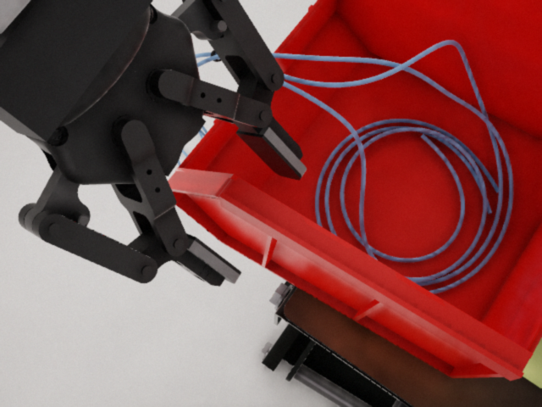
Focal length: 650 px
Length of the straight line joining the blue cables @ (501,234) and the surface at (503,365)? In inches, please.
6.9 inches
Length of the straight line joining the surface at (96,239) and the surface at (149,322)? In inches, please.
19.4 inches
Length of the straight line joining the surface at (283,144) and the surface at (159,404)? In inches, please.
18.9 inches
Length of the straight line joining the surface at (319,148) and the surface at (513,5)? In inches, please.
6.4 inches
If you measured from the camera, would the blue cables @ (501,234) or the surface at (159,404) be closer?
the blue cables @ (501,234)
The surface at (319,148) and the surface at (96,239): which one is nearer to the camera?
the surface at (96,239)
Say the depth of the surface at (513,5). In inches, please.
15.8 inches
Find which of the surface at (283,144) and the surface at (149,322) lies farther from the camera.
the surface at (149,322)
